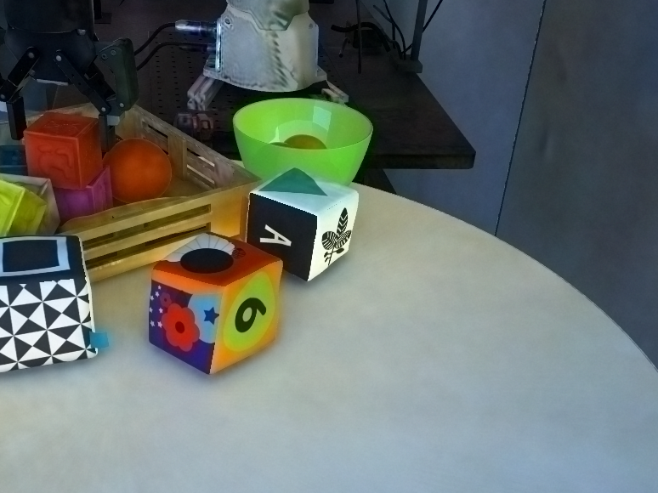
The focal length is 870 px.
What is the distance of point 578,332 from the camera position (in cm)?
79.1

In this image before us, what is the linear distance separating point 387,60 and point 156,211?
2.856ft

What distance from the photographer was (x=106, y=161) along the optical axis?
0.906 meters

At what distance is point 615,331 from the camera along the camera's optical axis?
0.797 metres

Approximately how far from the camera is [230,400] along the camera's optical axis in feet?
2.204

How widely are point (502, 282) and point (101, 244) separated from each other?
0.384 meters

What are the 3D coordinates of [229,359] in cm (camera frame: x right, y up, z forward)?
(-7.9, -9.0, 69.6)

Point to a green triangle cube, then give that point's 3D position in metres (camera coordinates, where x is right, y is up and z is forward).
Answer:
(295, 229), at (-0.031, 0.015, 0.799)

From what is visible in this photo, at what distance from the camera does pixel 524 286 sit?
0.857 metres

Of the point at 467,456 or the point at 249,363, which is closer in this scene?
the point at 467,456

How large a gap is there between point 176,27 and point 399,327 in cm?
76.5

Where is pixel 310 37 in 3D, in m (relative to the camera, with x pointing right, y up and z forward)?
(-0.027, 0.305, 1.304)

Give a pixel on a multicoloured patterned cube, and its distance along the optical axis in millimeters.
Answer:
(218,287), 656 millimeters

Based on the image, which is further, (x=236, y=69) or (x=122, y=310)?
(x=236, y=69)

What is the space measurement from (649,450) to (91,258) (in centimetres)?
50.1

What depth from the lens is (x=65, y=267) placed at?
2.183ft

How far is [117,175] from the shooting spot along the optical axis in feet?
2.944

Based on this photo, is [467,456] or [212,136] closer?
[467,456]

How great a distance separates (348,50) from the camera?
1.628m
